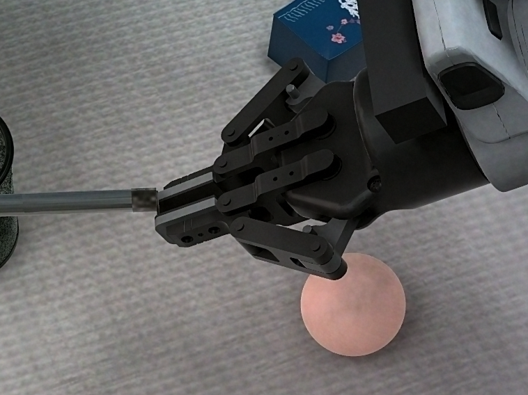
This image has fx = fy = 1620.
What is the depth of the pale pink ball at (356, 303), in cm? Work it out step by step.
Physical span ≈ 6.1 cm
Edge pixels: (310, 333), (398, 278)
Span in the image = sqrt((398 - 310)^2 + (333 - 278)^2) = 104 px
Depth = focal length * physical span / span in the image = 1620 * 6.1 / 104 = 95.0 cm
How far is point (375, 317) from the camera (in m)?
0.94
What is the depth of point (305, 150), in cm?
82.0
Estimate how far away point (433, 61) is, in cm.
71.4
